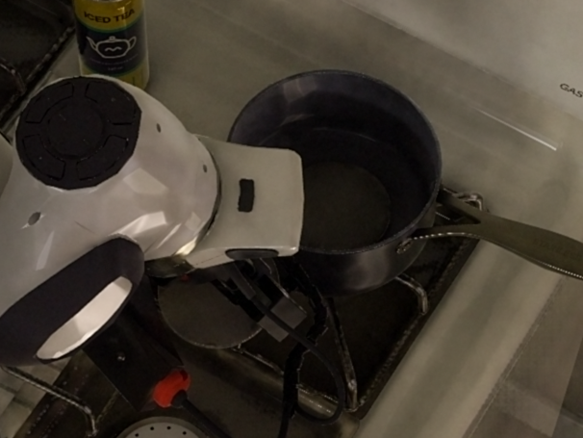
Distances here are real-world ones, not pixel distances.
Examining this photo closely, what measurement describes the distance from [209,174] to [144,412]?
40.8 cm

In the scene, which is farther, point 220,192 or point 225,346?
point 225,346

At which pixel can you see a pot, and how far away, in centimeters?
(358, 132), 168.0 centimeters

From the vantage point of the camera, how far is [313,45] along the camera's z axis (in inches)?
69.65

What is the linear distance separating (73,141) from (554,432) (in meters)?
1.518

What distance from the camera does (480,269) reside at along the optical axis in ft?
5.482

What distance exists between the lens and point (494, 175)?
171.6cm

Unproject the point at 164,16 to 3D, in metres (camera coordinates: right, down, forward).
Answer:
(-0.109, -0.173, 1.790)

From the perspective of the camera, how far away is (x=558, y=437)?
2575 millimetres

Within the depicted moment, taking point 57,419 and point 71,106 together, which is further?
point 57,419

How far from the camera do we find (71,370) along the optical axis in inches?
63.74

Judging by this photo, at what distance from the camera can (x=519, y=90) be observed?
1.690m

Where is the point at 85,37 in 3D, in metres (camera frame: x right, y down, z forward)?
(-0.164, -0.145, 1.667)

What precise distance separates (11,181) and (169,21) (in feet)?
2.099

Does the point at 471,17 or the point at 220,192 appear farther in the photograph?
the point at 471,17

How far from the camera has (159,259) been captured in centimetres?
126.7

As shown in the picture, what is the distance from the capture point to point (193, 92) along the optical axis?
68.95 inches

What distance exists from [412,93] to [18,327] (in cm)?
64.1
